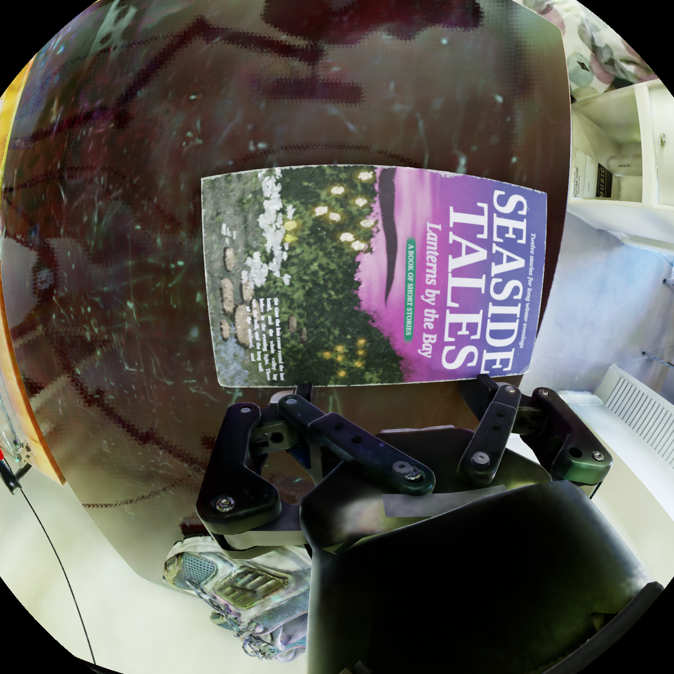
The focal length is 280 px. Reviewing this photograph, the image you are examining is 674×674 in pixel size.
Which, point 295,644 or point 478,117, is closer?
point 478,117

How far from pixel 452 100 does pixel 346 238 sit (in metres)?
0.112

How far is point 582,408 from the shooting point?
3.372 feet

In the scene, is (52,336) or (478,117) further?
(52,336)

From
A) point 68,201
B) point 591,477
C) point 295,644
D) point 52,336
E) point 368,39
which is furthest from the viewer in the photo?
point 295,644

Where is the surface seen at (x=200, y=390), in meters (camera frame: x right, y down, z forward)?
(-0.092, 0.036, 0.175)

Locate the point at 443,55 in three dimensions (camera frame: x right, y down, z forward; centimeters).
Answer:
(6.3, -16.8, 10.1)

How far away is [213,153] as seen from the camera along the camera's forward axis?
4.89 inches

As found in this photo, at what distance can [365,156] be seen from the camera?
128 millimetres

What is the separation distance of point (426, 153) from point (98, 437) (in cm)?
34.9

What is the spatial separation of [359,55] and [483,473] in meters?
0.203

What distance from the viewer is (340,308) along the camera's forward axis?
12.5 cm

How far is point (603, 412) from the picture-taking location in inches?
39.45

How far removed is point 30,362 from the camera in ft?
0.547

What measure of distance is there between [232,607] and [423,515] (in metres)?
0.282

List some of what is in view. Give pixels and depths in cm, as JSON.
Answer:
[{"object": "rounded cylinder", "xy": [614, 172], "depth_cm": 62.5}, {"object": "book", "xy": [340, 237], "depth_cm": 11.6}]

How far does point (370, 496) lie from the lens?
6.9 cm

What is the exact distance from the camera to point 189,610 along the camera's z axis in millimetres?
359
